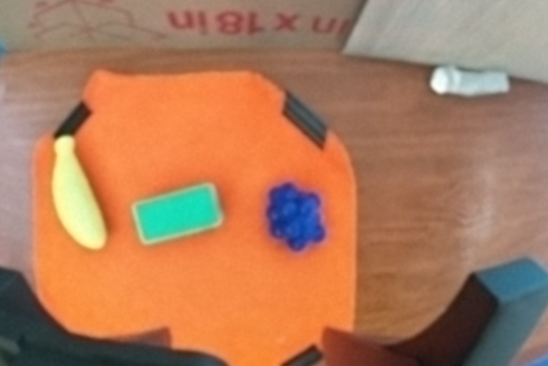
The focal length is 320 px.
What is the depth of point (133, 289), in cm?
24.3
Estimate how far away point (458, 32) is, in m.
0.225
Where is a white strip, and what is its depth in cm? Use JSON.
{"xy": [463, 86], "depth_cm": 27.6}
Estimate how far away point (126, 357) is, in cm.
3.1
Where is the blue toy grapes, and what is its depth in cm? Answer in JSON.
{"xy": [286, 220], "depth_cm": 23.2}
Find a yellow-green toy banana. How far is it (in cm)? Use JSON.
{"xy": [86, 227], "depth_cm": 22.0}
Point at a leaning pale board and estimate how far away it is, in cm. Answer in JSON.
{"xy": [529, 17], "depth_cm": 18.1}
